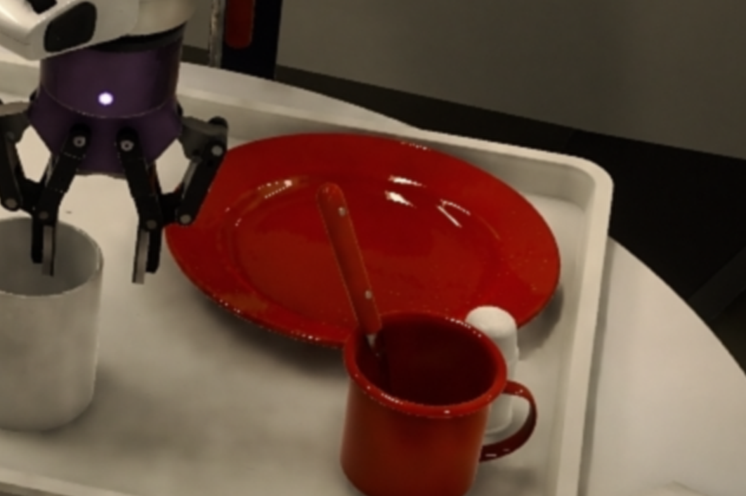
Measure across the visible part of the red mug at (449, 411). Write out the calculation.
Actual size ≈ 11.3 cm
Opposite edges: (345, 408), (537, 415)
Apparent size = √((537 - 345)² + (415 - 408)²) = 192 px
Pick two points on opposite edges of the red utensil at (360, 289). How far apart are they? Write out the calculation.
Actual size ≈ 12.0 cm
Opposite edges: (325, 184), (390, 379)
Apparent size = √((390 - 325)² + (379 - 184)²) = 206 px
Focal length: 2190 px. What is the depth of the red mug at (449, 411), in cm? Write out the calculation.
Depth = focal length · actual size / apparent size = 2190 · 11.3 / 192 = 128.9 cm
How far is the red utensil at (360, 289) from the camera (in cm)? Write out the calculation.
Depth = focal length · actual size / apparent size = 2190 · 12.0 / 206 = 127.6 cm
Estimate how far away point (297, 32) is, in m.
3.10
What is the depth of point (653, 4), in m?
2.95
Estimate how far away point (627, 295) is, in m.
1.44
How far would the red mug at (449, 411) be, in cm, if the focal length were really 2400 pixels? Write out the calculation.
Depth = focal length · actual size / apparent size = 2400 · 11.3 / 192 = 141.2 cm
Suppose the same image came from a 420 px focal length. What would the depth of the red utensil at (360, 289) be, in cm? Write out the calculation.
Depth = focal length · actual size / apparent size = 420 · 12.0 / 206 = 24.5 cm
